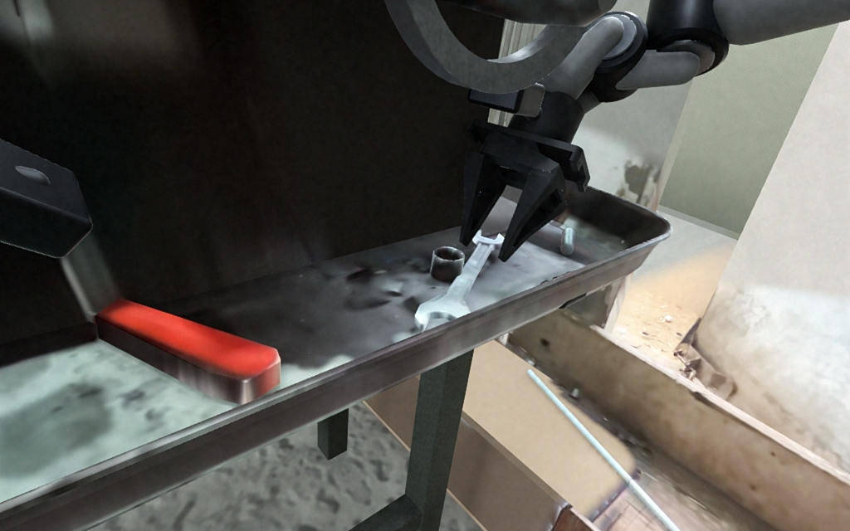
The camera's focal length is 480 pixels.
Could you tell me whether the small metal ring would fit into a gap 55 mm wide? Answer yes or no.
yes

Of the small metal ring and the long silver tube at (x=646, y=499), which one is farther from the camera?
the long silver tube

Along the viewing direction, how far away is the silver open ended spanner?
~350 mm

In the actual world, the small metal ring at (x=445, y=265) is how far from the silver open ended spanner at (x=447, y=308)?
~50 mm

